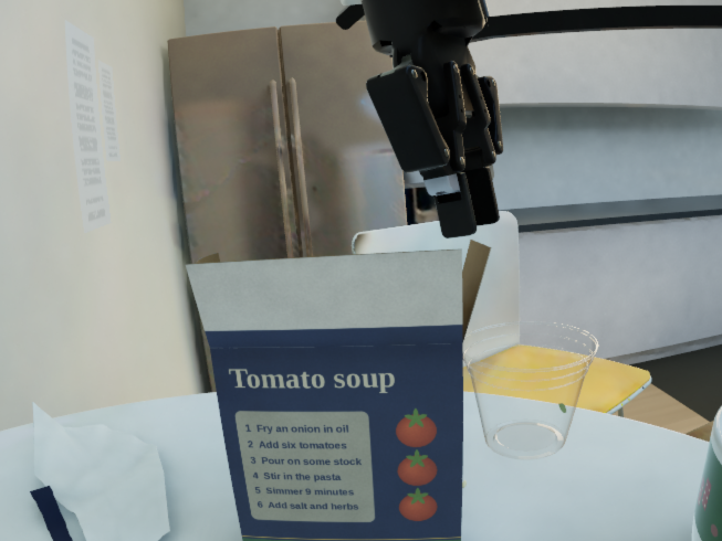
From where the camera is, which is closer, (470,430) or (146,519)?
(146,519)

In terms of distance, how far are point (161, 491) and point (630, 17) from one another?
890 millimetres

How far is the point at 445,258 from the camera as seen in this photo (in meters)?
0.205

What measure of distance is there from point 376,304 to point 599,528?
185 mm

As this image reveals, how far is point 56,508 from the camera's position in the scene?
0.305m

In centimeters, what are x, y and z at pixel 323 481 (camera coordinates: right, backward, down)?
(-1.6, -24.4, 9.5)

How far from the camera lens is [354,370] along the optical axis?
23.2 cm

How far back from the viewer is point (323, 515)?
247 millimetres

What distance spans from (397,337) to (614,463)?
0.207 metres

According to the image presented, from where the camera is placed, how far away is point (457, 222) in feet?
1.111

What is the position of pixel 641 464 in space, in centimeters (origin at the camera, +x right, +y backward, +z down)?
(18.2, -32.2, 12.4)

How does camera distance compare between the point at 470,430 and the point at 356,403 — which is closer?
the point at 356,403

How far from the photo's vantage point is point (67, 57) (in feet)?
3.649

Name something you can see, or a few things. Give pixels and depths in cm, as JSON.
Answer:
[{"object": "dark thin strip", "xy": [59, 524], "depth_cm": 29.3}, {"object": "dark blue box", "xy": [314, 394], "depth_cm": 23.5}, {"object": "clear plastic cup", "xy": [542, 402], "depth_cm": 32.8}]

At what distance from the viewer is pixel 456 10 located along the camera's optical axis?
30.7cm

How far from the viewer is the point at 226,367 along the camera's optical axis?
23.7 cm

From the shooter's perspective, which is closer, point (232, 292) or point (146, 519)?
point (232, 292)

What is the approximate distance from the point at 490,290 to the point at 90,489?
1.116m
